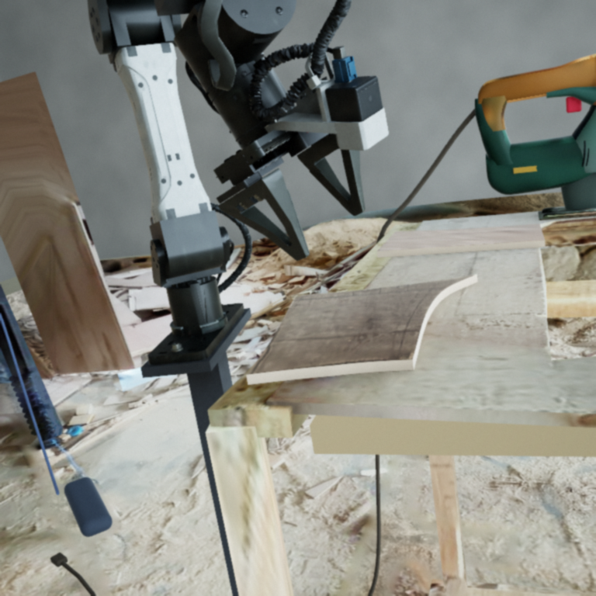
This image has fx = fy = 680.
The camera sees the black power cord located at (386, 225) at a depth of 109 centimeters.
The camera sees the standing plywood sheet located at (42, 141) at a depth of 228 centimeters.
The camera sees the surface at (400, 242) at a depth of 93 centimeters.
The camera sees the surface at (226, 443) at a depth of 49 centimeters.
The camera sees the surface at (385, 434) at a depth of 46 centimeters.
